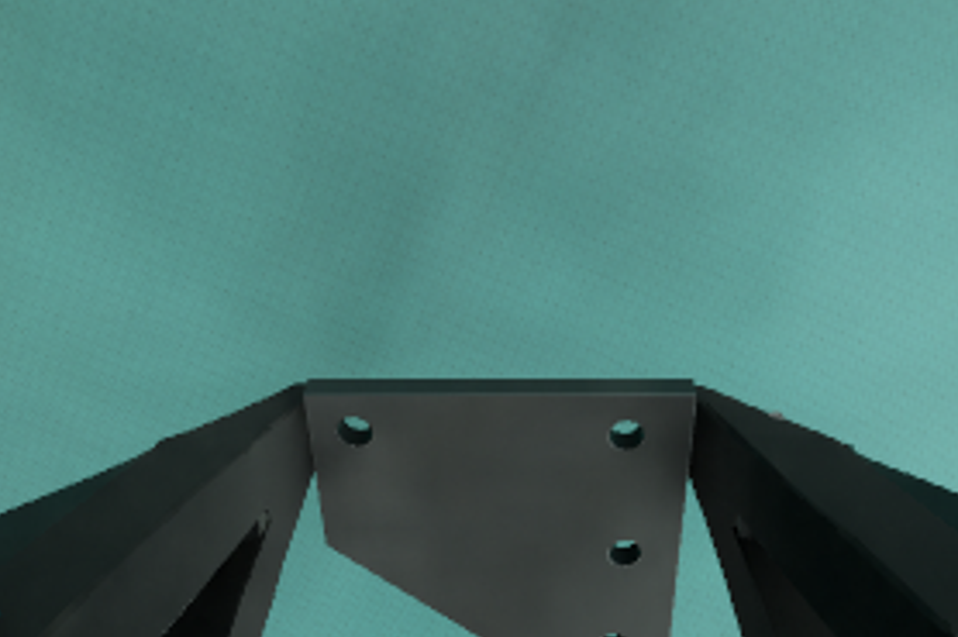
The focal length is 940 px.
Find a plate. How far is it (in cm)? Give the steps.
Pixel: (439, 473)
Edges: (324, 530), (682, 530)
Apparent size = 682 - 324 = 358 px
Real size ≈ 5.3 cm
Depth = focal length · real size / apparent size = 940 · 5.3 / 358 = 13.9 cm
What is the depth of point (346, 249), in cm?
18.7
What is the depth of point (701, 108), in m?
0.173
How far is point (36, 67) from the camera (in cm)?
16.8
